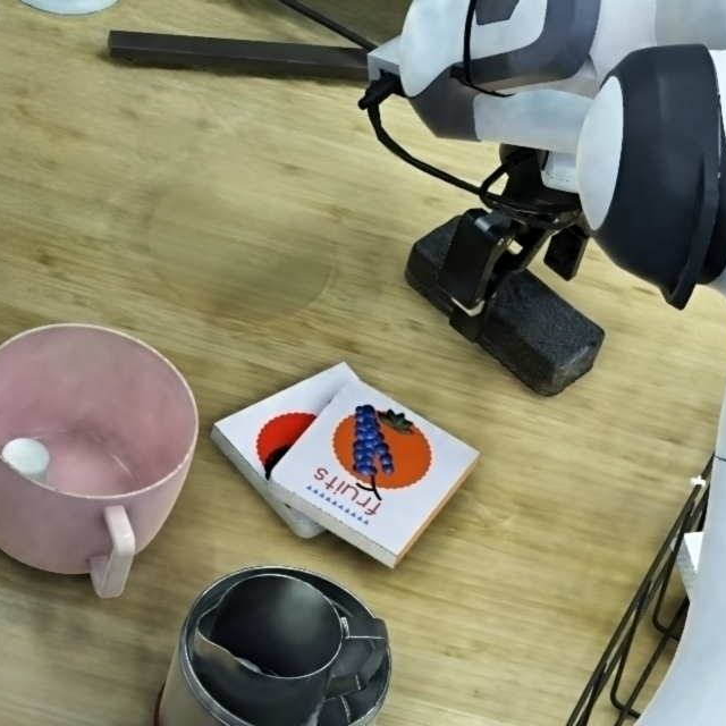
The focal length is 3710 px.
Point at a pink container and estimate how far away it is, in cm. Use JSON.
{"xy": [100, 490], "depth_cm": 211.6}
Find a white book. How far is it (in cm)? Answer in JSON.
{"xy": [353, 470], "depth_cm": 214.8}
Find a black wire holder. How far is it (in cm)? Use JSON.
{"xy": [665, 574], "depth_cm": 212.7}
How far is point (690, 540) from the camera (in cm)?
213.3
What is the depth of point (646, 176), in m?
1.569
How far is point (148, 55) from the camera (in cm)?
235.2
